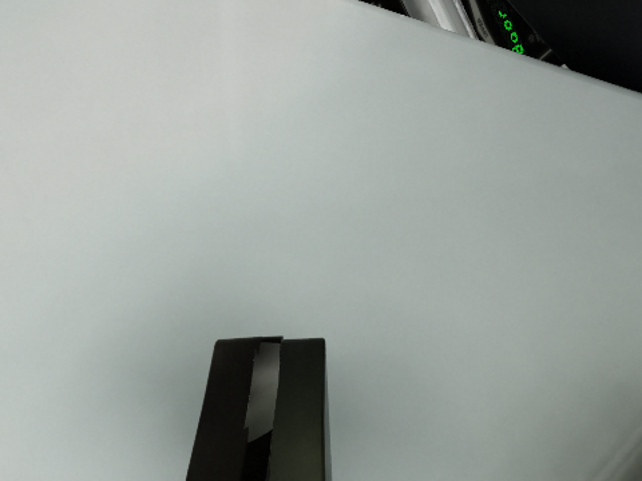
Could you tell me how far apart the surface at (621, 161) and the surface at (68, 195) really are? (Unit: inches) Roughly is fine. 4 inches
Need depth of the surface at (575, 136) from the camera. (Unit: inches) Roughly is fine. 7 inches
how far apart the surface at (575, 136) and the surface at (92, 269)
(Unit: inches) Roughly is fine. 4 inches
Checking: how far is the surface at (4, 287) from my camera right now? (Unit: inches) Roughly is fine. 7 inches
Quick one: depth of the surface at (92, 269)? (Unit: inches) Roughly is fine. 7 inches
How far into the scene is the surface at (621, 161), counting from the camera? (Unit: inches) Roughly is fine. 6 inches
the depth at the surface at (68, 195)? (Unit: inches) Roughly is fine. 8 inches
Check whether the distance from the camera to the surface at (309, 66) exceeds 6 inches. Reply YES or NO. YES
